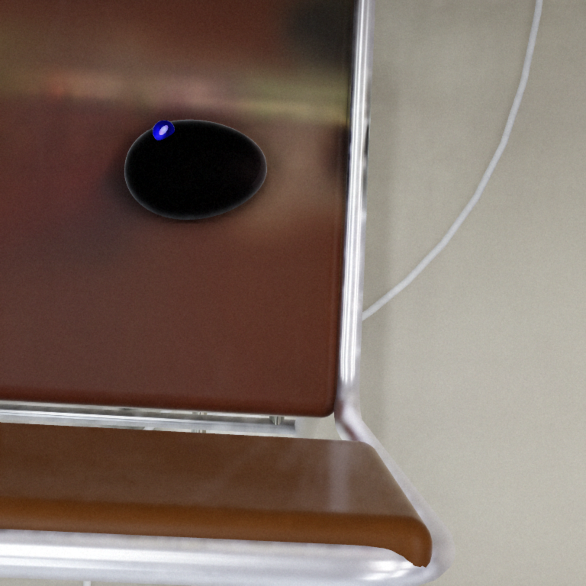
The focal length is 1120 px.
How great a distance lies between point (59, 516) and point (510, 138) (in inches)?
37.80

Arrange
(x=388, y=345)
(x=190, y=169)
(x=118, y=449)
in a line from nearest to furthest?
(x=118, y=449) → (x=190, y=169) → (x=388, y=345)

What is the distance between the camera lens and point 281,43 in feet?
2.712

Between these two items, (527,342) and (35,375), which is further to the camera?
(527,342)

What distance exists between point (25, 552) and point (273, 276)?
41.0cm

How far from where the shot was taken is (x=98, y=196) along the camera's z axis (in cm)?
80.0

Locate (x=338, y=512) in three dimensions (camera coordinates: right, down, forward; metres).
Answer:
(0.018, 0.086, 0.440)

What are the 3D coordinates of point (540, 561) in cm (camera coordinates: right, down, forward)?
(27.1, 29.4, 122.6)

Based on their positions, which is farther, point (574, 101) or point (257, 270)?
point (574, 101)

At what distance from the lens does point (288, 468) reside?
51.1 centimetres

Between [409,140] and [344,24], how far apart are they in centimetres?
45.3

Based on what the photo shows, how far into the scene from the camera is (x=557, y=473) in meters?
1.240

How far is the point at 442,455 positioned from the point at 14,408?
0.532 metres

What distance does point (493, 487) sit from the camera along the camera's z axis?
1.232 metres

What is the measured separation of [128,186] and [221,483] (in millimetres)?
363

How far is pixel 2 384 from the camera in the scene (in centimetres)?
77.6

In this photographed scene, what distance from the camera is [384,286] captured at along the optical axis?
125.2cm

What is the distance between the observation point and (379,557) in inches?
16.82

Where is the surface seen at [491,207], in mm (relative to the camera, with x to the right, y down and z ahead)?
(226, -97, 1272)

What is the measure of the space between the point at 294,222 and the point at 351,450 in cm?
27.9

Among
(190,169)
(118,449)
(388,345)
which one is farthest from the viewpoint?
(388,345)

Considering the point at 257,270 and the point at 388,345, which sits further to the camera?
the point at 388,345

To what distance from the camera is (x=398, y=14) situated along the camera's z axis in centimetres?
129.3
